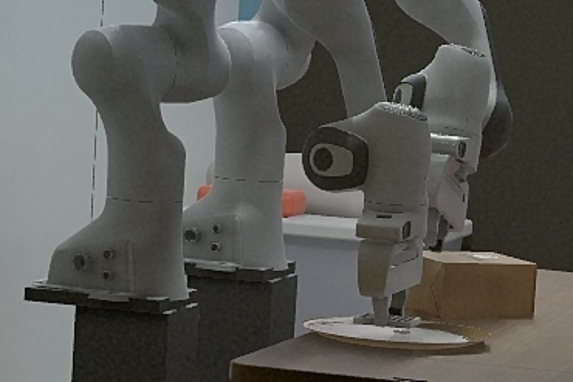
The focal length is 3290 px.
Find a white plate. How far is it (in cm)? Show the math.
Pixel: (449, 337)
Edges: (303, 327), (487, 338)
Size in pixels = √((487 − 303)² + (338 − 327)²) = 184 px
True size ≈ 25.9 cm
Depth = focal length × true size / size in pixels = 3290 × 25.9 / 184 = 463.1 cm
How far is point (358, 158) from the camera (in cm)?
443.3
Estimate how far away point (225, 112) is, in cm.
513.5
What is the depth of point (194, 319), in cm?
477.9
